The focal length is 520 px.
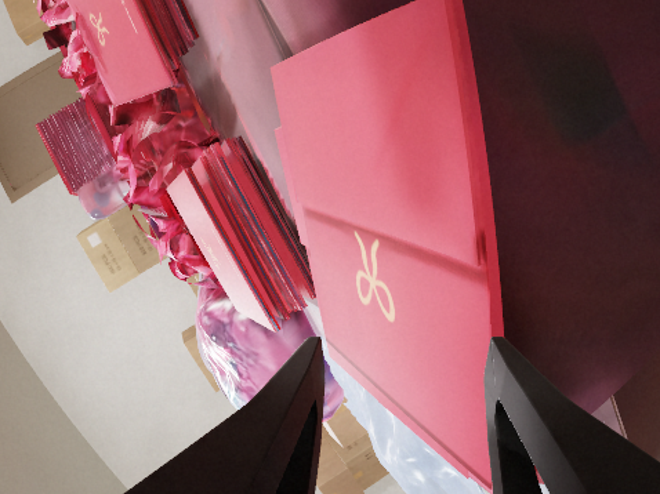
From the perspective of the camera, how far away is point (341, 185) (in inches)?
7.33

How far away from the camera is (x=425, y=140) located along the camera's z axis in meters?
0.126

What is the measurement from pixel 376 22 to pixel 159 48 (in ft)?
0.874

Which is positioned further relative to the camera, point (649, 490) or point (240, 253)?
point (240, 253)

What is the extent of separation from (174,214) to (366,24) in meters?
0.400

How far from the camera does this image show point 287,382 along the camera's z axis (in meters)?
0.091

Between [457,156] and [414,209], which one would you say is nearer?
[457,156]

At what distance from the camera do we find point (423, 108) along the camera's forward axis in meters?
0.123

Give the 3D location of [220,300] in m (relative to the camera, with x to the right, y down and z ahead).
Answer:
(-0.131, 0.062, 0.603)

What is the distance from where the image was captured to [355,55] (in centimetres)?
14.8

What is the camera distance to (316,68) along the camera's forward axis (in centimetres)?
17.7

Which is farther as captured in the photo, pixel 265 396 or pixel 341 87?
pixel 341 87

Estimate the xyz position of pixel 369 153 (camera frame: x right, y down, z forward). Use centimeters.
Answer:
(1.2, -2.9, 15.8)

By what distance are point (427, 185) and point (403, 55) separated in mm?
34

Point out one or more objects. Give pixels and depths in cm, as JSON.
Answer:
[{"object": "red paper gift bag", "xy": [381, 226], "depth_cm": 16.5}]

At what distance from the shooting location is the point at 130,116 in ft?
1.665

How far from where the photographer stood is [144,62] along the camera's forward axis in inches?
14.43

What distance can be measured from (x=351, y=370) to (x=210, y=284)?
1.173ft
